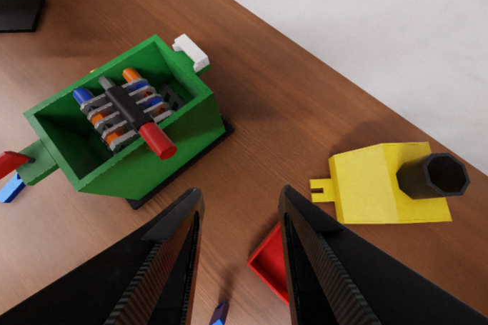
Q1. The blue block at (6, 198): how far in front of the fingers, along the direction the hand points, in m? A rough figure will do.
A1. approximately 0.16 m

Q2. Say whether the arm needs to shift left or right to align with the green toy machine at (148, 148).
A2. left

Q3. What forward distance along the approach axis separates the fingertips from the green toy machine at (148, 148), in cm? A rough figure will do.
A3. approximately 12 cm

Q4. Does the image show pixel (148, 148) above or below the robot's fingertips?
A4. above

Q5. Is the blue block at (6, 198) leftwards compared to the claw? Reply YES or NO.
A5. YES

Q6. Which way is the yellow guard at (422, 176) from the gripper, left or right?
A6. right

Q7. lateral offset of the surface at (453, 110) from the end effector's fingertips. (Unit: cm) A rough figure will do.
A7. right 32 cm

